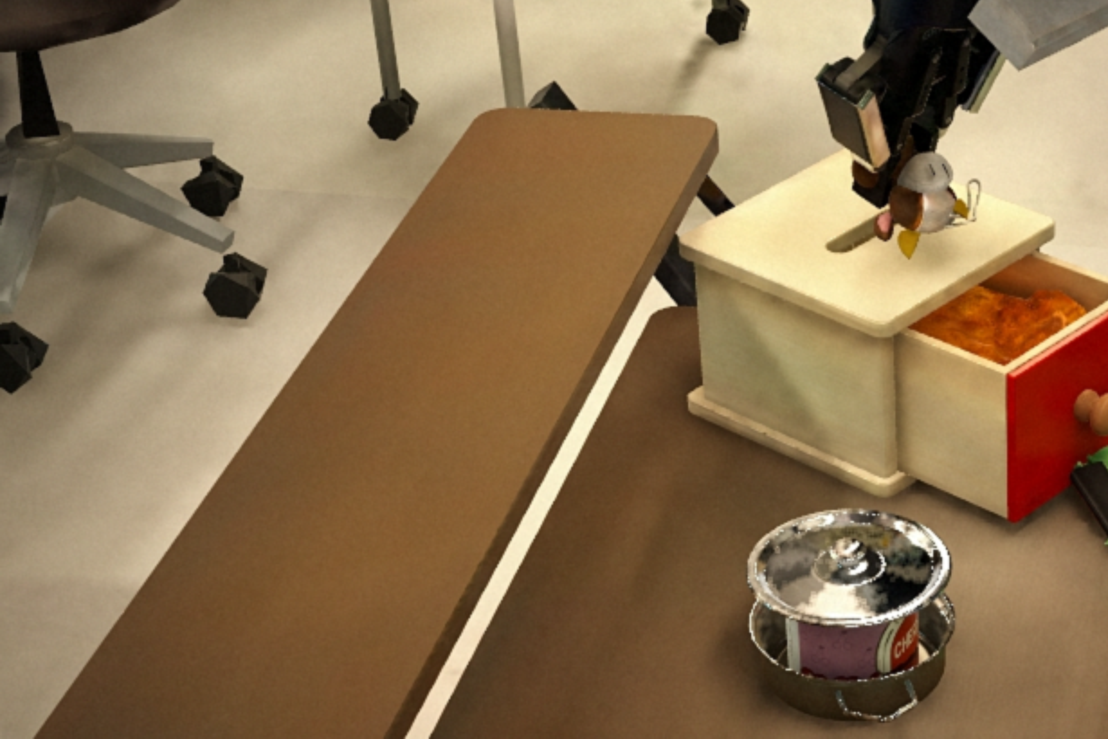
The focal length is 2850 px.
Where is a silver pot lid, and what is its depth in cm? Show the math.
Position in the image: (802, 557)
Opposite edges: (745, 567), (950, 567)
Span in the image = 950 − 745 = 205 px
Actual span ≈ 9.8 cm
Distance = focal length × actual span / span in the image = 2850 × 9.8 / 205 = 136.2 cm
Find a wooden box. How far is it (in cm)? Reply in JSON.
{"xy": [844, 408], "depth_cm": 152.1}
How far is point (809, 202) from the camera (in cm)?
158.4
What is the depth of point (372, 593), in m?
1.25
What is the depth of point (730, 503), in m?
1.53
